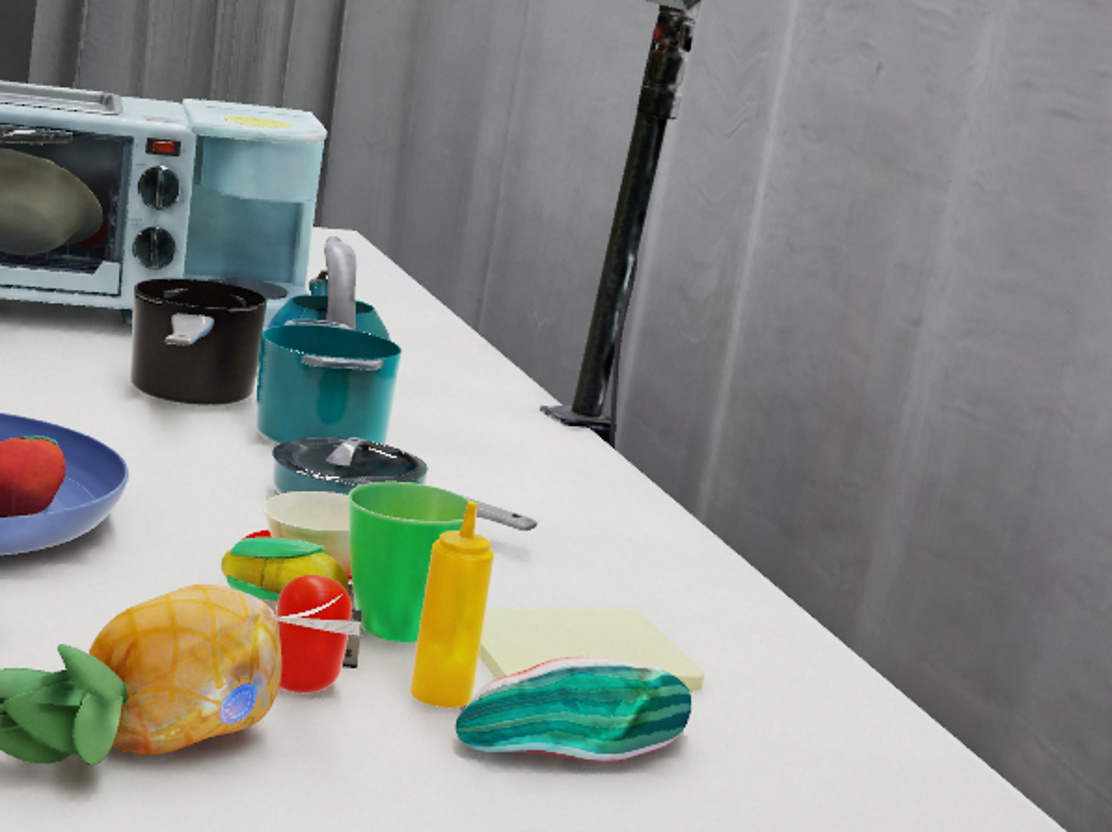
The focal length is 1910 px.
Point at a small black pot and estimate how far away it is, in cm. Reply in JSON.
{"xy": [187, 358], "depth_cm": 157.9}
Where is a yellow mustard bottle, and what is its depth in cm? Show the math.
Pixel: (461, 618)
Opposite edges: (439, 707), (471, 500)
Apparent span = sqrt((471 - 439)^2 + (707 - 500)^2) = 209 px
Physical span: about 11.7 cm
Distance = focal length * physical span / apparent span = 1910 * 11.7 / 209 = 106.9 cm
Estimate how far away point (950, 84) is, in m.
1.619
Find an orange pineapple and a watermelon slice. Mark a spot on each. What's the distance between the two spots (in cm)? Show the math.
Orange pineapple: pixel (226, 670), depth: about 93.8 cm
Watermelon slice: pixel (626, 700), depth: about 100.0 cm
Gap across the image: about 20.4 cm
Depth gap = 100.0 - 93.8 = 6.2 cm
Distance = sqrt(gap across the image^2 + depth gap^2) = sqrt(20.4^2 + 6.2^2) = 21.3 cm
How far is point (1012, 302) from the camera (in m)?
1.482
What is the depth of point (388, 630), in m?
1.138
